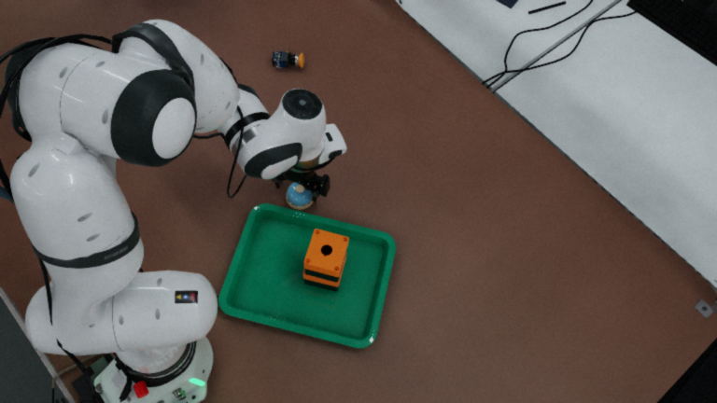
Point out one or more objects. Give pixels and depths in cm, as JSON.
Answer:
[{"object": "green tray", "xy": [264, 283], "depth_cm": 119.6}]

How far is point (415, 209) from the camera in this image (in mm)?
1305

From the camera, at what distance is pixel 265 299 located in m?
1.180

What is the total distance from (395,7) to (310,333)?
95.9 cm

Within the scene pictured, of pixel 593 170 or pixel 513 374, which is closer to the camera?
pixel 513 374

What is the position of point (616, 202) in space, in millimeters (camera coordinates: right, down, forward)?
(627, 3, 1349)

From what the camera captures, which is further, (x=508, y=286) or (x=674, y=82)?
(x=674, y=82)

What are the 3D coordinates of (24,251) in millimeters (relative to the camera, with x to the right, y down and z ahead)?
(-720, 108, 1197)

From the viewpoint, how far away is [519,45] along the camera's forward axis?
5.141 ft

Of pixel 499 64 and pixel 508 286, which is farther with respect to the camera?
pixel 499 64

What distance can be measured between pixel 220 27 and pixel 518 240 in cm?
96.5

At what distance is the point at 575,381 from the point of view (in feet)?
3.772

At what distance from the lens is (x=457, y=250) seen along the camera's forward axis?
4.149 ft

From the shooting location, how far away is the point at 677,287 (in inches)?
49.56

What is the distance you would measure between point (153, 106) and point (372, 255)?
757mm

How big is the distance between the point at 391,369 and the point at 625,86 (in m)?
1.015

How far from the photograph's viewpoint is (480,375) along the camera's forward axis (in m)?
1.142

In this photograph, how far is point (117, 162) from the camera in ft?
4.293
